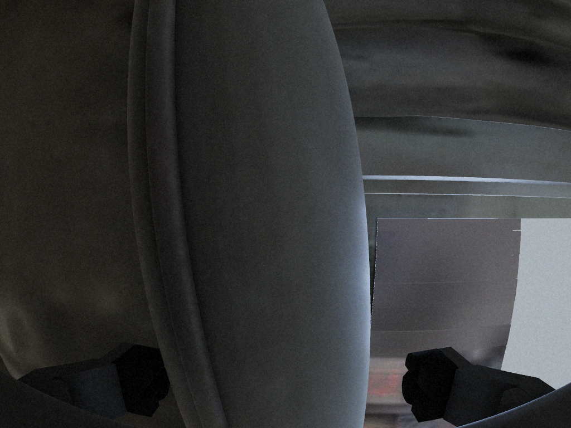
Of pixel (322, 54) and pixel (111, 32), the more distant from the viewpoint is pixel (111, 32).
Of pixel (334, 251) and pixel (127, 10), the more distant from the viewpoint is pixel (127, 10).
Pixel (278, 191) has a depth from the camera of 0.065m.
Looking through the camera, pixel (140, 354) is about 0.073m away.
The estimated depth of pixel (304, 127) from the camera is 0.074m.
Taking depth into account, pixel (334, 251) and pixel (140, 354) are 0.067m apart.
